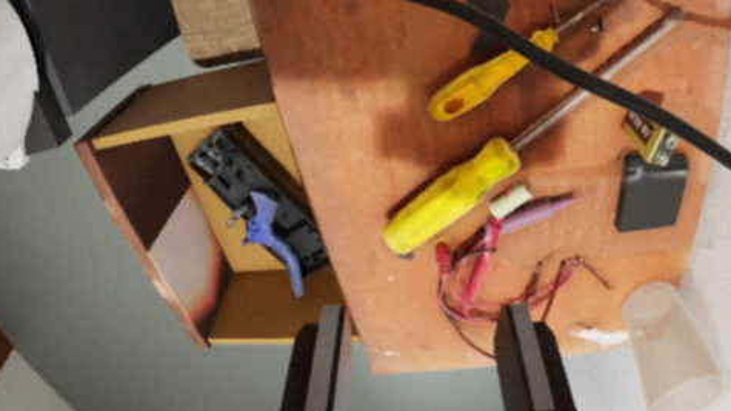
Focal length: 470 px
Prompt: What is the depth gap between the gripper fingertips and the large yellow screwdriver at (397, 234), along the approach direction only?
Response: Roughly 15.6 centimetres.

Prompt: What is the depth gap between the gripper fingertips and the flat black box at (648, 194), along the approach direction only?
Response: Roughly 16.4 centimetres.

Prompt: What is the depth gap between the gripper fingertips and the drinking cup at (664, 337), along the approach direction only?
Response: Roughly 11.4 centimetres.

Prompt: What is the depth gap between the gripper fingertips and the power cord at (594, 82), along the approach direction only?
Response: Roughly 3.1 centimetres.

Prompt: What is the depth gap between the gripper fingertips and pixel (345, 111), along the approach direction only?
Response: Roughly 18.4 centimetres.

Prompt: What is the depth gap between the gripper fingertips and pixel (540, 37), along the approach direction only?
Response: Roughly 16.8 centimetres.

